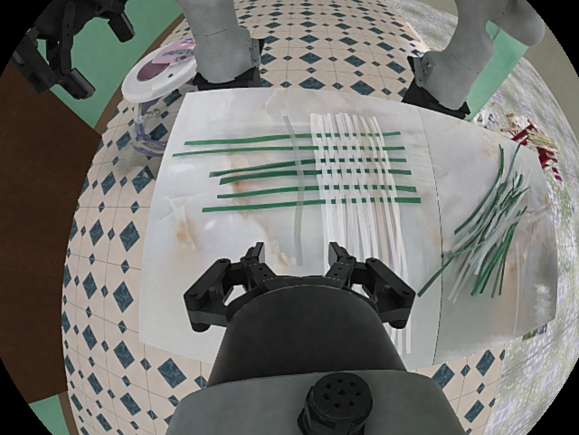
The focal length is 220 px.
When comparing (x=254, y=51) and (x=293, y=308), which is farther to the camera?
(x=254, y=51)

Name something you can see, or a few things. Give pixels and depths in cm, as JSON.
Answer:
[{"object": "translucent plastic strip", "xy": [298, 256], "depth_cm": 34.2}]

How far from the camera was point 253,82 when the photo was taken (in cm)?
53.6

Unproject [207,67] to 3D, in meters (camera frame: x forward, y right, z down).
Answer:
(0.434, -0.202, -0.369)

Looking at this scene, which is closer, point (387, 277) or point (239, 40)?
point (387, 277)

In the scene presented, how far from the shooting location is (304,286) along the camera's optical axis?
80 millimetres

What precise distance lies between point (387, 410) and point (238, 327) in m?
0.056

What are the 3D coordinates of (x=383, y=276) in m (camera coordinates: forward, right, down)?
(0.134, 0.062, 0.039)

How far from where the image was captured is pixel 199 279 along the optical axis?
13.1cm

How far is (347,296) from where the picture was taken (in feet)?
0.255

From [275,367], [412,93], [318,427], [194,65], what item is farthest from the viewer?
[194,65]

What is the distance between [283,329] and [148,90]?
3.646ft

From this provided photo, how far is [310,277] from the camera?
14.0 centimetres

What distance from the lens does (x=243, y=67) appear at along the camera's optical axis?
46.2 cm

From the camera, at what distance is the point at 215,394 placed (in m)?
0.034

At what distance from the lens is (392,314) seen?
0.111m

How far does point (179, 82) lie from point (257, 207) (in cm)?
78.1

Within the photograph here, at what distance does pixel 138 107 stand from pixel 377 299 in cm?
118.2
